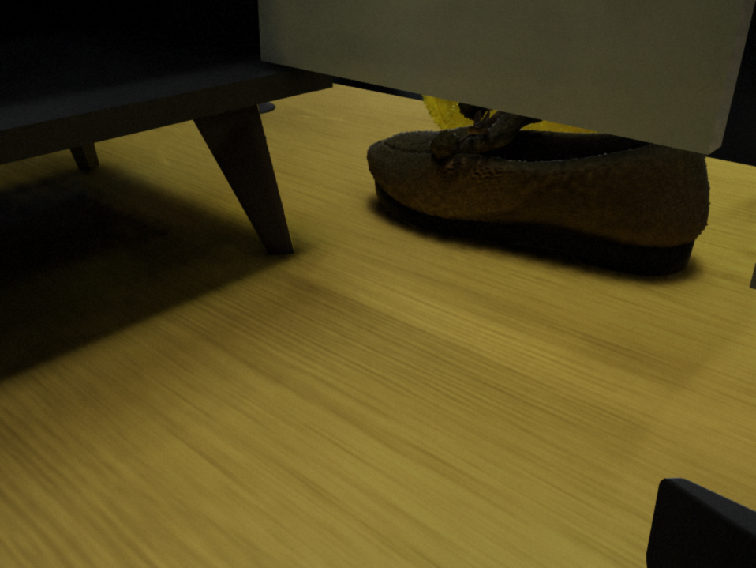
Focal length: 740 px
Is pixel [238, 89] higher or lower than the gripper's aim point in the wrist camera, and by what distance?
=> up by 0.9 centimetres
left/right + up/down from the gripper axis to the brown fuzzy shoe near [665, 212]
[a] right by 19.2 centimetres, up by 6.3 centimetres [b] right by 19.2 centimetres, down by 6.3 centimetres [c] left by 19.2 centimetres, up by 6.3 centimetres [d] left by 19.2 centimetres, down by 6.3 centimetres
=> b
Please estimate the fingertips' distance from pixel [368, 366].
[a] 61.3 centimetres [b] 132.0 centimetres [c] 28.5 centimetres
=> c
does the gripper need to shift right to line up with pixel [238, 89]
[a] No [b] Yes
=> a
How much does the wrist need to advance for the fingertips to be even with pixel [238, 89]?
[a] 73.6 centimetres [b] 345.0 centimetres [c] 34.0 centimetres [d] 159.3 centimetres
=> c
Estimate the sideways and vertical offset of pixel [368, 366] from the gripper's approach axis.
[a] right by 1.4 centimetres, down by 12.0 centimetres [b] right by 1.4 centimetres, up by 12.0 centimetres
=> a
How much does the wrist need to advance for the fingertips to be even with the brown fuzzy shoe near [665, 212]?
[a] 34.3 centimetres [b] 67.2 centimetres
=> a
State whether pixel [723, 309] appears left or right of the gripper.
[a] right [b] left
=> a
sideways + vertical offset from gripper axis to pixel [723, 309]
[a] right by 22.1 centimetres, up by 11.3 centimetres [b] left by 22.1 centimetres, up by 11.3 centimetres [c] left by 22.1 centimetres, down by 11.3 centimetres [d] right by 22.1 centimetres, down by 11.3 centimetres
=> d
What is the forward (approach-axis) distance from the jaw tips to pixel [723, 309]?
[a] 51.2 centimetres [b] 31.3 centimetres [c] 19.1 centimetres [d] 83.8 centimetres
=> b
